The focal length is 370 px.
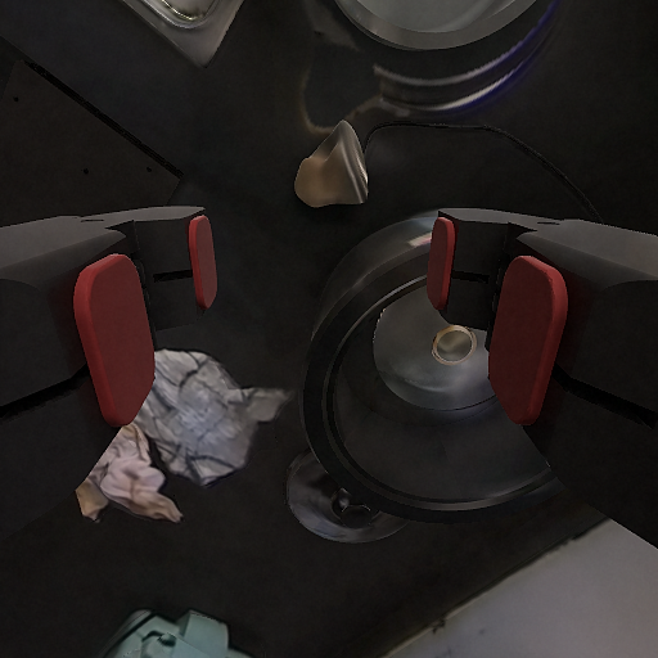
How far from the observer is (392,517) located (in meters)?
0.501

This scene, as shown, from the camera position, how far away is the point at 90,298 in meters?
0.065

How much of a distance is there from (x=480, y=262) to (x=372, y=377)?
9.68 inches

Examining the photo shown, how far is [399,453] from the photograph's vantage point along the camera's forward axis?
1.128ft

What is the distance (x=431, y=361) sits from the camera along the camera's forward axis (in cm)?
34.7

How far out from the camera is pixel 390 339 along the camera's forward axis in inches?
13.38

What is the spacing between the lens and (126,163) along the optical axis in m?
0.685

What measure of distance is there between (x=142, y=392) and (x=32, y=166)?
2.788ft

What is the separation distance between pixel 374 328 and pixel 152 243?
9.59 inches

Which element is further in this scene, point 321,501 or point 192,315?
point 321,501

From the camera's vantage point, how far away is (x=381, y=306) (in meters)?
0.240

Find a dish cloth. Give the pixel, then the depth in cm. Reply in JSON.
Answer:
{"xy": [204, 423], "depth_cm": 45.8}

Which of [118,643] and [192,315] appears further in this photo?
[118,643]

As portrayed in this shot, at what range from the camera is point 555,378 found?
2.73 inches

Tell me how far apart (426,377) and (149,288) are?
11.12 inches

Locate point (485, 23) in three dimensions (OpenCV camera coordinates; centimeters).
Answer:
(10.5, -20.5, 24.8)

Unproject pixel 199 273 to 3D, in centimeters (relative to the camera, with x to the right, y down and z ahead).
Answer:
(-4.7, -2.0, 13.4)

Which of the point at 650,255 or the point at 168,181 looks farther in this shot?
the point at 168,181
